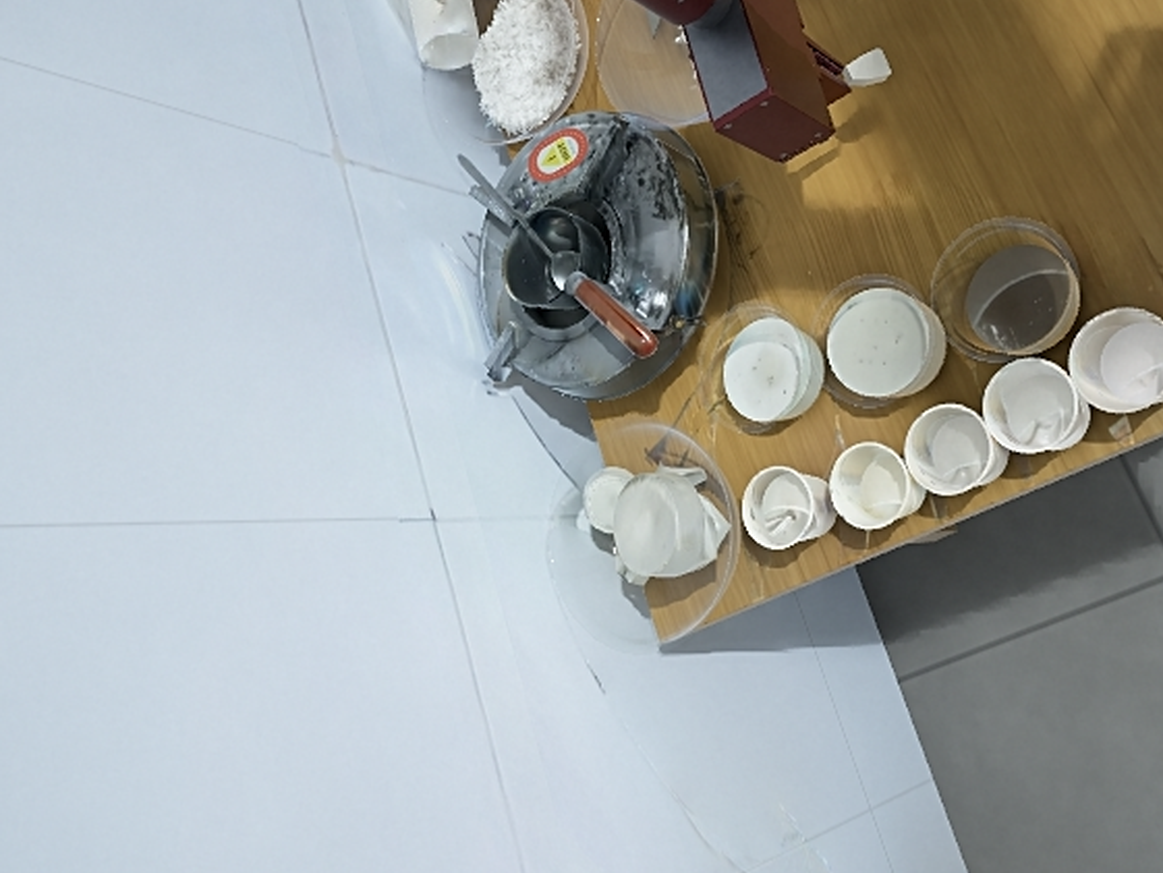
Operator: Judging by the image, how wide do you think the clear tub @ [877, 357] is in cm?
Robot: Approximately 10.3cm.
Operator: Where along the depth axis is the white cup @ [946, 434], counting from the camera in cm?
Robot: Looks like 80.5cm.
